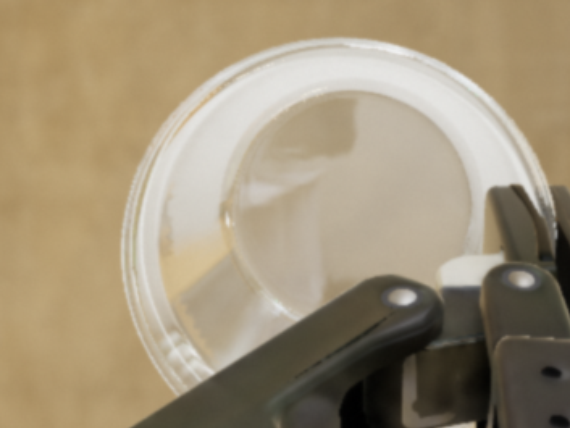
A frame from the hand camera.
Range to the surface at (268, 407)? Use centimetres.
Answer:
About 9.6 cm.
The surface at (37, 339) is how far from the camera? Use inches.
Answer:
About 9.8 in.
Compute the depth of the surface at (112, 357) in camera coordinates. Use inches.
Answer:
About 9.6 in.
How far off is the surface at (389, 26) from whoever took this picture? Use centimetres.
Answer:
About 21.7 cm.
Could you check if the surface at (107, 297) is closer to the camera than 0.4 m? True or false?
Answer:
True.
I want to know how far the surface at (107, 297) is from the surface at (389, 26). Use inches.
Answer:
About 4.4 in.
